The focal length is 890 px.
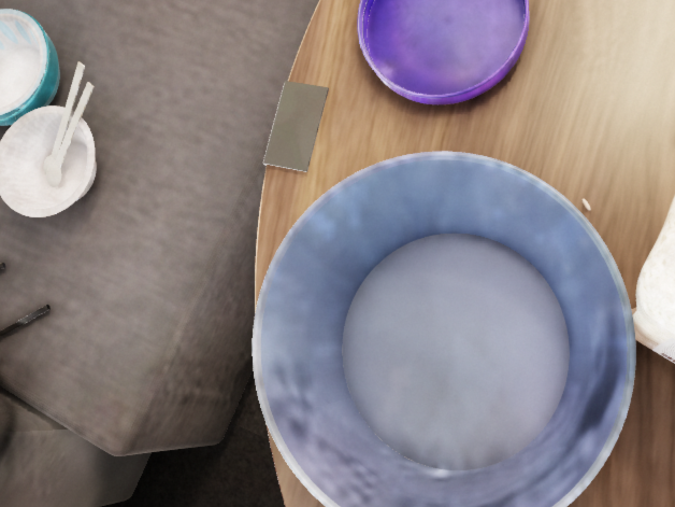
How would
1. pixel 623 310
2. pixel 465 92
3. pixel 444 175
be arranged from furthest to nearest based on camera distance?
1. pixel 465 92
2. pixel 444 175
3. pixel 623 310

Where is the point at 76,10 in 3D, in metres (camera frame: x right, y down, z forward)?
(-0.389, -0.362, 1.304)

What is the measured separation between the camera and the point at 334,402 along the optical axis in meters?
0.46

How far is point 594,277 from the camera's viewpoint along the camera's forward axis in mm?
408

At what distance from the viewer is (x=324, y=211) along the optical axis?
0.43 m

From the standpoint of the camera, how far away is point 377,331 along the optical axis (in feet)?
1.57

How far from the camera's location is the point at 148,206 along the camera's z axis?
1223mm

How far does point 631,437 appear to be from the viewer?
44.2cm

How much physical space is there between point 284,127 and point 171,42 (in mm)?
807

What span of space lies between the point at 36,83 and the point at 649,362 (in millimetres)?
995

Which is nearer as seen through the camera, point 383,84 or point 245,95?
point 383,84

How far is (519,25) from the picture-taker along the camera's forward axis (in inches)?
19.04

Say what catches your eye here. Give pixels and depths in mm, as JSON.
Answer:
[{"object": "blue bowl", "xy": [497, 291], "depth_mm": 465}, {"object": "purple lid", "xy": [414, 32], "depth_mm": 499}]

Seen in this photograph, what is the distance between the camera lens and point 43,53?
1.21 metres

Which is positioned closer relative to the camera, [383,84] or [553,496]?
[553,496]

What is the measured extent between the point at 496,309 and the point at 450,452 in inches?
2.98

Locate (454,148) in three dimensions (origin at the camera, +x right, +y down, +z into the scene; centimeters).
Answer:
(6.3, -5.7, 48.5)

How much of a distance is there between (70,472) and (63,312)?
0.26 metres
